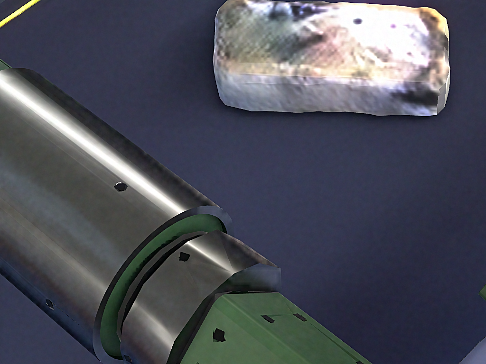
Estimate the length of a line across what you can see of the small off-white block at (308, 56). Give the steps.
True size: about 12.3 cm
Edge pixels: (213, 53), (448, 61)
Size in the image = sqrt((448 - 213)^2 + (61 - 53)^2) = 235 px
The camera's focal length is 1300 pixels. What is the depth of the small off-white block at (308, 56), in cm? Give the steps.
Depth = focal length * true size / size in the image = 1300 * 12.3 / 235 = 68.0 cm
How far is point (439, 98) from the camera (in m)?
0.691
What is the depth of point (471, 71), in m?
0.721
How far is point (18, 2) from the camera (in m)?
0.747
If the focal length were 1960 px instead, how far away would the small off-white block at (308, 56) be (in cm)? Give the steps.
Depth = focal length * true size / size in the image = 1960 * 12.3 / 235 = 102.6 cm
